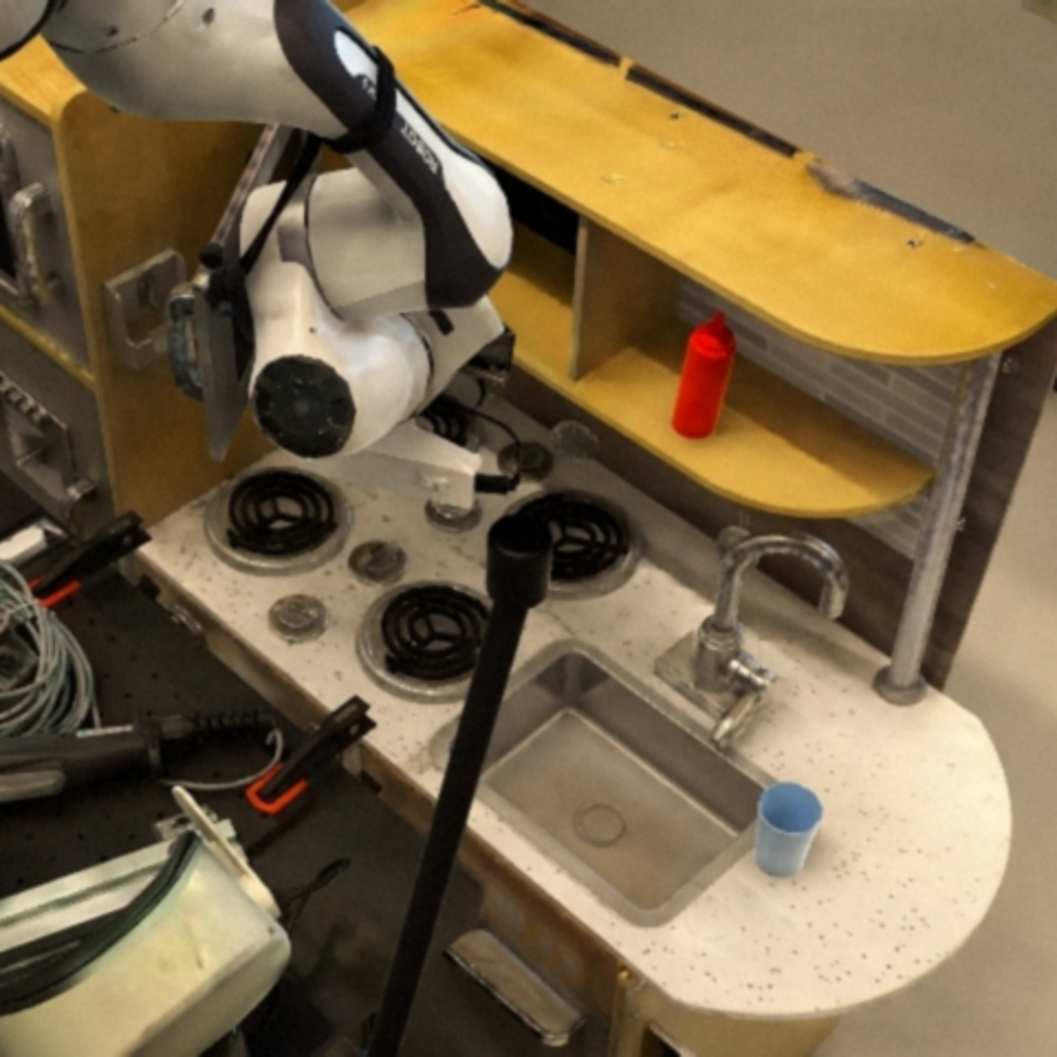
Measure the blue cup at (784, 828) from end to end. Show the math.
Physical span ≈ 7.4 cm
Endpoints: (773, 876), (796, 784)
Span in the image = √((796 − 773)² + (876 − 784)²) = 95 px
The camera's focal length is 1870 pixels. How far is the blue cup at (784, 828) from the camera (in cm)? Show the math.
Depth = focal length × physical span / span in the image = 1870 × 7.4 / 95 = 145.7 cm
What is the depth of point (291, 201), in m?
1.166
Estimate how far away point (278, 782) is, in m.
1.290
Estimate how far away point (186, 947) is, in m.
1.060
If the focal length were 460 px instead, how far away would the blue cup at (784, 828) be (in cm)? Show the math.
Depth = focal length × physical span / span in the image = 460 × 7.4 / 95 = 35.8 cm
